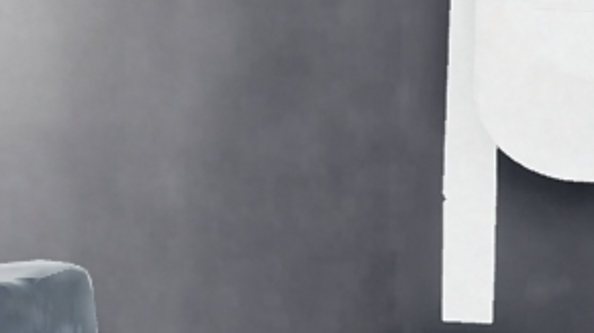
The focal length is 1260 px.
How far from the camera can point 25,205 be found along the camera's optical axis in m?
0.235

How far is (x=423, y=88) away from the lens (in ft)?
0.740

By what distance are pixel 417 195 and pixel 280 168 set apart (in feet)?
0.083

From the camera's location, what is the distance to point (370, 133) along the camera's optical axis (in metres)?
0.227

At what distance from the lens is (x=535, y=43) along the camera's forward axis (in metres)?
0.204

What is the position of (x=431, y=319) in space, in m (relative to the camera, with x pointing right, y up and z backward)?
(0.025, -0.028, -0.230)

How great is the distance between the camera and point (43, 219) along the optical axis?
0.235m

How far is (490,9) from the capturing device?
0.210 m

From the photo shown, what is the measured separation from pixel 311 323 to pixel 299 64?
4.7 centimetres

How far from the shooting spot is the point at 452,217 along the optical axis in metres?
0.227

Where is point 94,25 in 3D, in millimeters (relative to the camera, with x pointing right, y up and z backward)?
(-36, 25, -230)

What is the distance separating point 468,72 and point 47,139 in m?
0.077

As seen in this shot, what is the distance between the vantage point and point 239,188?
0.757 feet

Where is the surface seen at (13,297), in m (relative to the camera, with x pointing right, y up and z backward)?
(-0.015, -0.007, -0.067)

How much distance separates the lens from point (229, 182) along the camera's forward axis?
0.231 m

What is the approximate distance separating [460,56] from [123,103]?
0.061m
